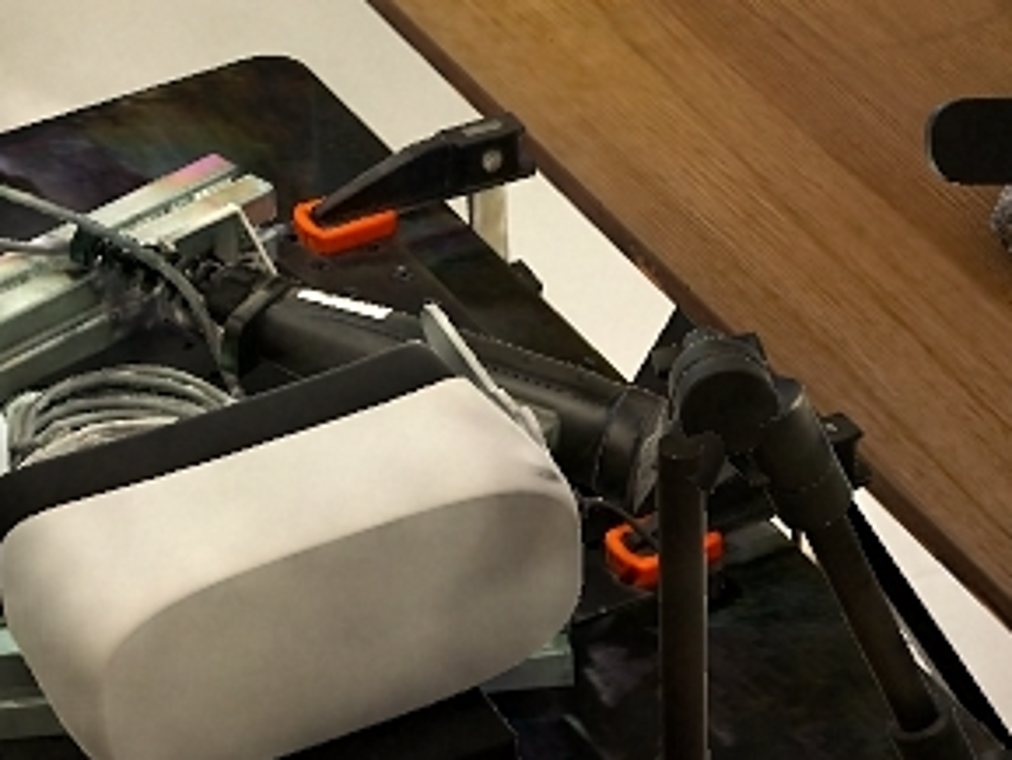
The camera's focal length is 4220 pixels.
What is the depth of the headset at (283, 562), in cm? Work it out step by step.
Real size ≈ 18.9 cm
Edges: (28, 663), (549, 457)
Apparent size = √((549 - 28)² + (663 - 457)²) = 560 px
Distance = focal length · real size / apparent size = 4220 · 18.9 / 560 = 142.4 cm
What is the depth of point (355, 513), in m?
1.395
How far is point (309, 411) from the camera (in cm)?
144.6
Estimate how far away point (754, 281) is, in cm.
179.1
